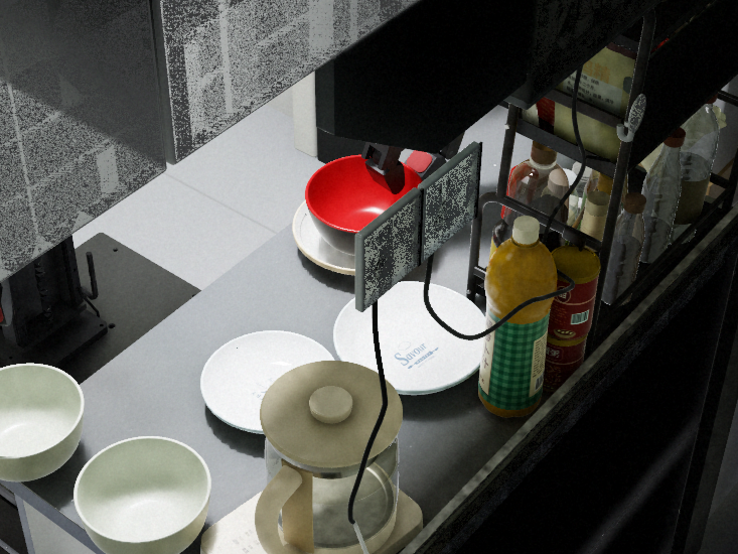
The segment joining the pale green bowl at pixel (x=129, y=481) and point (x=47, y=409) has a length of sixteen centimetres.
The estimated depth of point (x=729, y=265) from the camera is two hundred five centimetres.
Of the two, point (x=30, y=343) and point (x=402, y=360), the farther is point (x=30, y=343).
The camera sees the pale green bowl at pixel (x=129, y=481) at a depth of one hundred sixty-four centimetres.
Out of point (x=712, y=289) and point (x=47, y=409), the one further from the camera is point (x=712, y=289).
